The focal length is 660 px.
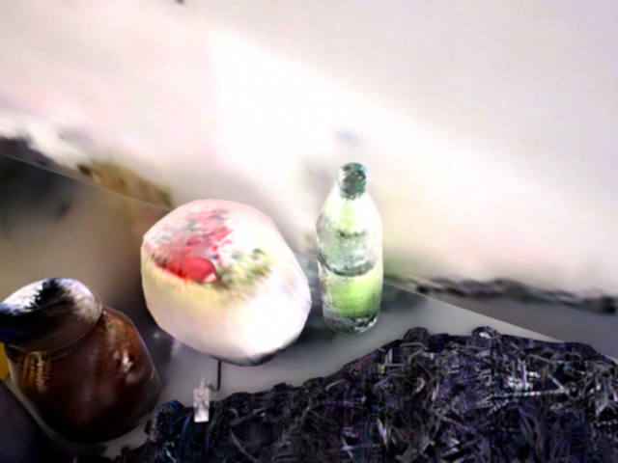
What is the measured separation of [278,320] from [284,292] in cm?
2.8

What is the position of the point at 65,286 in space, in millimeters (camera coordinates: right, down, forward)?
(-217, 49, 586)

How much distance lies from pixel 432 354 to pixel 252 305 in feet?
0.629

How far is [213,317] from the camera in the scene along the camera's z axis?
2.028ft

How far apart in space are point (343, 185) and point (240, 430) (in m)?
0.245

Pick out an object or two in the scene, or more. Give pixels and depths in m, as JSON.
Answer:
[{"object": "green bottle", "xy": [352, 245], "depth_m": 0.641}, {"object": "white container", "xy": [225, 279], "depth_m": 0.621}]

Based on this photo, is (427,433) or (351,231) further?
(351,231)

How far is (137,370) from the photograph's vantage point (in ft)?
2.120

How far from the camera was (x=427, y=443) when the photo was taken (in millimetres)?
544

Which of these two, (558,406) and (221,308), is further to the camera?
(221,308)

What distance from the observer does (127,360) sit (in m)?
0.630

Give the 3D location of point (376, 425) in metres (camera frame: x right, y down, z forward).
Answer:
(0.059, 0.172, 0.583)

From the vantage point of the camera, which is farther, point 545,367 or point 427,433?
point 545,367

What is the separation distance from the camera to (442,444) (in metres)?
0.545

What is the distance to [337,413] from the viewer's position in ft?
1.998

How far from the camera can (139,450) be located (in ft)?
2.022

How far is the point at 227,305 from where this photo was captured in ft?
2.031

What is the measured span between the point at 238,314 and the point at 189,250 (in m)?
0.077
